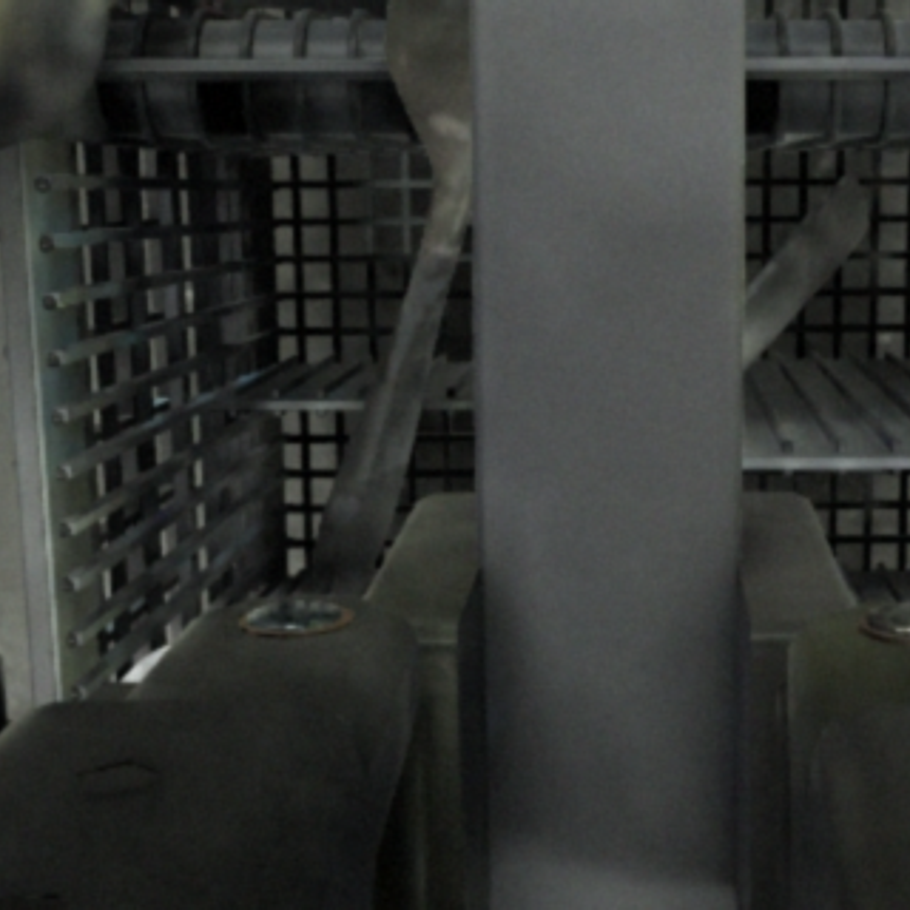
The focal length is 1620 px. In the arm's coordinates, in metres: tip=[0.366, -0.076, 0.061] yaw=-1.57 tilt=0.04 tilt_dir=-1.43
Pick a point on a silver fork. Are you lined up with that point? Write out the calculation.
Silver fork: at (388, 416)
Spot straight below the gripper: (605, 488)
Error right in the picture ≈ -0.033 m
Error up in the picture ≈ -0.004 m
Picture right, in the arm's axes = (cos(yaw), sin(yaw)) = (cos(-1.57), sin(-1.57)) = (0.001, -1.000)
Picture up, in the arm's axes = (-sin(yaw), cos(yaw)) = (1.000, 0.001)
Move = error right × picture right + error up × picture up = -0.033 × (0.001, -1.000) + (-0.004) × (1.000, 0.001) = (-0.004, 0.033) m
Target = tip + move = (0.366, -0.076) + (-0.004, 0.033) = (0.362, -0.043) m
Distance to move = √((-0.004)² + 0.033²) = 0.033 m
Lined up (within 0.02 m)? 0.033 ≥ 0.02, so no
